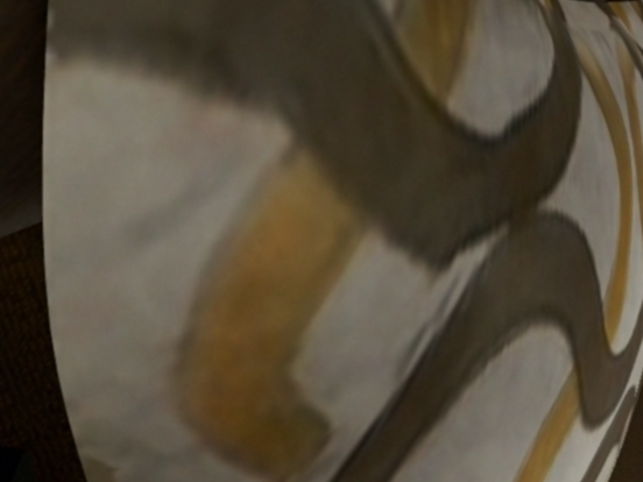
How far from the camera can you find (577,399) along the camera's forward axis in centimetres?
17.9

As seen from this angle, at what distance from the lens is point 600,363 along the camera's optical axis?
192 mm

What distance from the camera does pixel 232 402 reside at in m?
0.090

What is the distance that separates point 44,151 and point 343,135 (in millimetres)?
38

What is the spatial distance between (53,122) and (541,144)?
99 mm

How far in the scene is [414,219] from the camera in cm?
10.3

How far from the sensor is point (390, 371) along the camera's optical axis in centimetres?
11.1

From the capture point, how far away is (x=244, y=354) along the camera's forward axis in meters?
0.088

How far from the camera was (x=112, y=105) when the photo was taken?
0.062 metres

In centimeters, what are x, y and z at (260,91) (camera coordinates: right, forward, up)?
(-0.6, 7.4, 1.5)

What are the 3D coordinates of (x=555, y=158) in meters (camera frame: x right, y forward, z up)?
(0.046, 0.143, 0.016)

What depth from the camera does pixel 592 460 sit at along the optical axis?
0.214 m

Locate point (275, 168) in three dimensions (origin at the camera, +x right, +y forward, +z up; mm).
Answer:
(-5, 80, 8)

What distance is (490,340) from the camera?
0.431 feet
